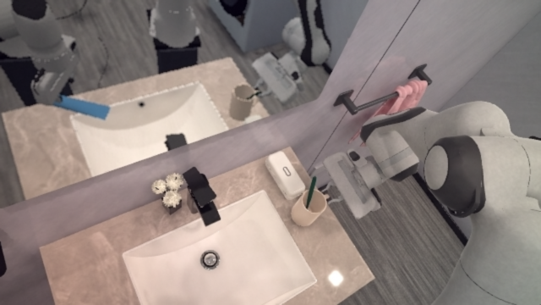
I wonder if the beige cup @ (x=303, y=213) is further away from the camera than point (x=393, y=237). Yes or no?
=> No
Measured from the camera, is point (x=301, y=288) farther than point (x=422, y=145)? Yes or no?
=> Yes
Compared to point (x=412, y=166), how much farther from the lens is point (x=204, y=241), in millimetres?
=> 239 millimeters
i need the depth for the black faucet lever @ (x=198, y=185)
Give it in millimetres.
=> 858 millimeters
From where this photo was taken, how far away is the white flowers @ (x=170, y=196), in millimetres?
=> 863 millimeters
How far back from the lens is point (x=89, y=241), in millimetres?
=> 891 millimeters
